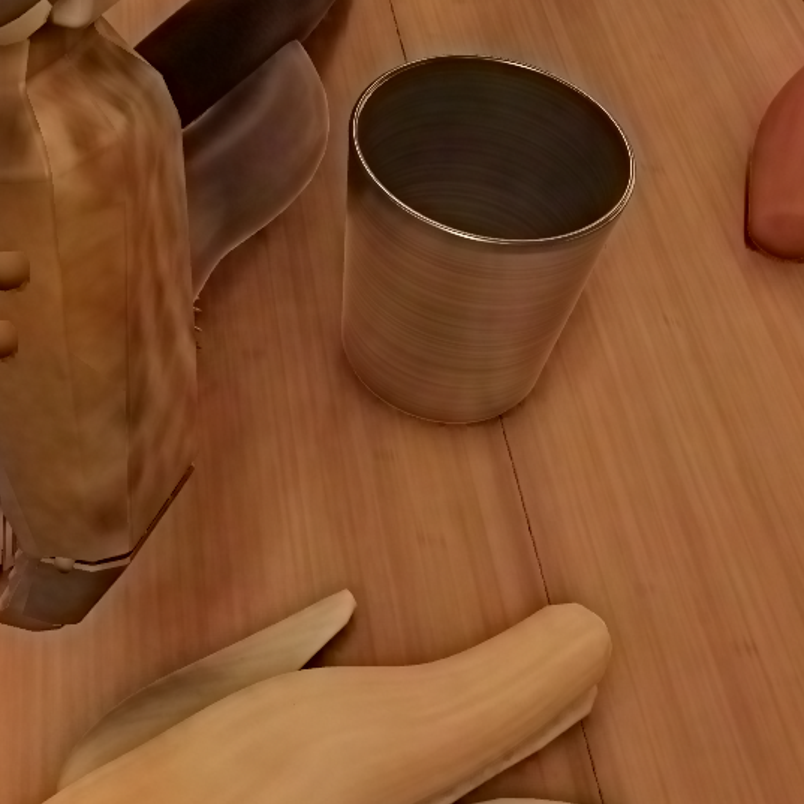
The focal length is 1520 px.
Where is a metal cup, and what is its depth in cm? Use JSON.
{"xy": [434, 279], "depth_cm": 33.7}
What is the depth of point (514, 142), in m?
0.382
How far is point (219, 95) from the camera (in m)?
0.391
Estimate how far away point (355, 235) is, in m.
0.354
